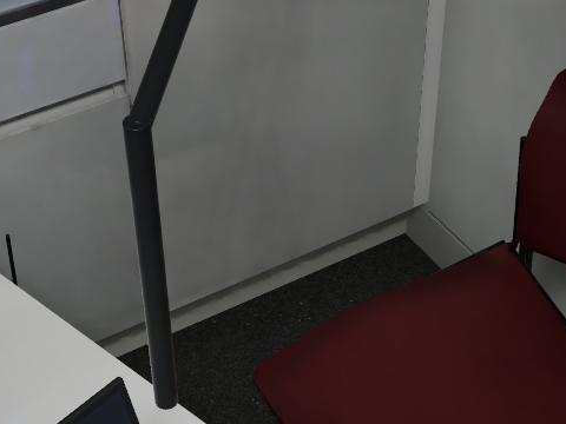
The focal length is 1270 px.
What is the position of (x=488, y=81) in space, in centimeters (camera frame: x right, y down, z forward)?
(36.5, -23.1, 226.6)

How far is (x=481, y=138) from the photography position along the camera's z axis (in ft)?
7.71

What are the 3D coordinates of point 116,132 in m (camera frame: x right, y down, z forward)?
(-0.270, -0.129, 2.055)

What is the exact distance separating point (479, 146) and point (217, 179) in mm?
500

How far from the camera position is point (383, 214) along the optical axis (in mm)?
2553

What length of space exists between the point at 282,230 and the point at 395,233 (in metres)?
0.39

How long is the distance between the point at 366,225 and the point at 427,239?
177mm

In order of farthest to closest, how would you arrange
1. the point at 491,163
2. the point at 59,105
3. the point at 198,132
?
the point at 491,163, the point at 198,132, the point at 59,105

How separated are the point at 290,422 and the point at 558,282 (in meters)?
0.82

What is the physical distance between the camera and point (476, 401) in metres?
1.70

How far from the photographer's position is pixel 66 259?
2.16m

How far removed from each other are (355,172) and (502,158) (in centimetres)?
28.6

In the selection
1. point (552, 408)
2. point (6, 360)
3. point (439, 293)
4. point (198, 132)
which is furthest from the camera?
point (198, 132)

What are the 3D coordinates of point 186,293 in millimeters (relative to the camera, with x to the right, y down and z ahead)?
(-180, 153, 2376)

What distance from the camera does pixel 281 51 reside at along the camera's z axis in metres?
2.15

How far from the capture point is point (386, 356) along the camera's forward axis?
5.676 ft

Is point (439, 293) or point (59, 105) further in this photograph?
point (59, 105)

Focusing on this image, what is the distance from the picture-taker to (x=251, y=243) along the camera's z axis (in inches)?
94.11

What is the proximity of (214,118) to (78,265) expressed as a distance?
346 mm

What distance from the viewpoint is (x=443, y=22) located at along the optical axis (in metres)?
2.32

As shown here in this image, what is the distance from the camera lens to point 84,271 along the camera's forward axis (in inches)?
86.64

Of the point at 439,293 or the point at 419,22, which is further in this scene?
the point at 419,22

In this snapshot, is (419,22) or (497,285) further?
(419,22)
